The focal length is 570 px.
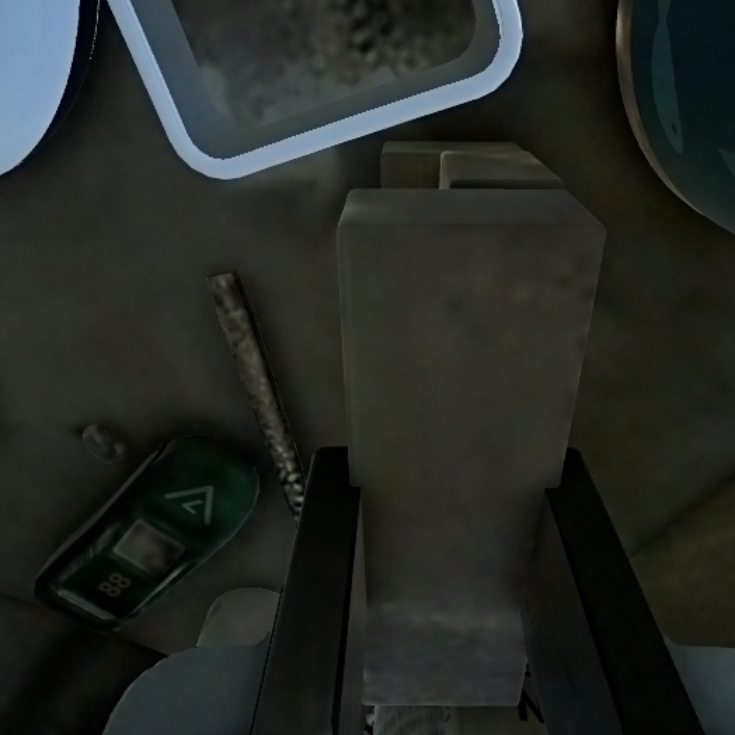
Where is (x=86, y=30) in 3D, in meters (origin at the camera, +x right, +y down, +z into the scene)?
(-0.046, -0.055, 0.094)

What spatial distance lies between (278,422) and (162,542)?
4.3 cm

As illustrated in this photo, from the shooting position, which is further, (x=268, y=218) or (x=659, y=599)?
(x=659, y=599)

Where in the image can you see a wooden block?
(432,479)

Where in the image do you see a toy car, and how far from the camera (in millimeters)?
(122, 567), 142 millimeters

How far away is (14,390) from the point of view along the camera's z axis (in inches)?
5.48

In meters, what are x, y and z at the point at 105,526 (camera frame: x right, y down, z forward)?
(-0.063, 0.039, 0.142)

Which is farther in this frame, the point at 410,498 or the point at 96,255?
the point at 96,255

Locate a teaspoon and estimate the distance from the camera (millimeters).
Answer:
[233, 316], 122 millimeters

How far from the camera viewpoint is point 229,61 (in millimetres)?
100

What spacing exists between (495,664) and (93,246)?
4.25 inches

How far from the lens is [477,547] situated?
70 mm

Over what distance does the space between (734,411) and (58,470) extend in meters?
0.167

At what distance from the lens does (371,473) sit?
6.5 centimetres

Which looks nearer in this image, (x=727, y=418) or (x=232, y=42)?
(x=232, y=42)

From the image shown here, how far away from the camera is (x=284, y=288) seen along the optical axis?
0.122m

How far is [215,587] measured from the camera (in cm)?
16.9

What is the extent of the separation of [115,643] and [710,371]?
18.4 cm

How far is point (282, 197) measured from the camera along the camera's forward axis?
0.368 feet

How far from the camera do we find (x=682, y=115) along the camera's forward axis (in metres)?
0.073
